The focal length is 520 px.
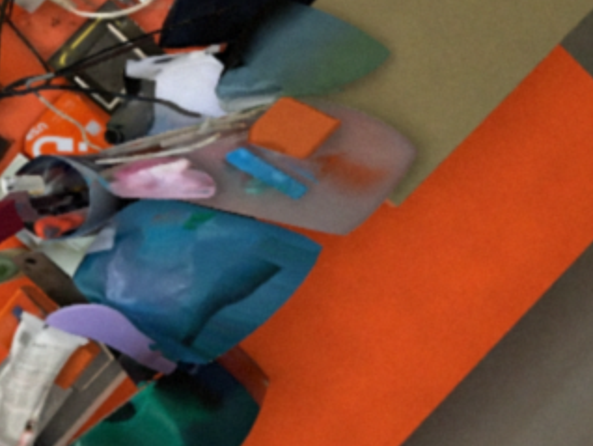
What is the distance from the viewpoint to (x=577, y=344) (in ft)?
2.653

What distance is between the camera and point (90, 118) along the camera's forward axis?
0.662 meters

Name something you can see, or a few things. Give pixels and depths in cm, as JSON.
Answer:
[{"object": "blue plastic bag", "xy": [174, 254], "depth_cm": 54.8}]

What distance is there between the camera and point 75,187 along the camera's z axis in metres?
0.561

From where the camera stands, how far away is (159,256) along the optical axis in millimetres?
548

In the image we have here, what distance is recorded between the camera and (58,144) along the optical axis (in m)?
0.667

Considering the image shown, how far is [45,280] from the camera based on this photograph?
1.908 ft

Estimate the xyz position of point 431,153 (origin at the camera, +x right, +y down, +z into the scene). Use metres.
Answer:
(0.148, -0.073, 0.536)

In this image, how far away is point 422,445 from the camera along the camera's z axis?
1.009 meters

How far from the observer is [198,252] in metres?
0.538
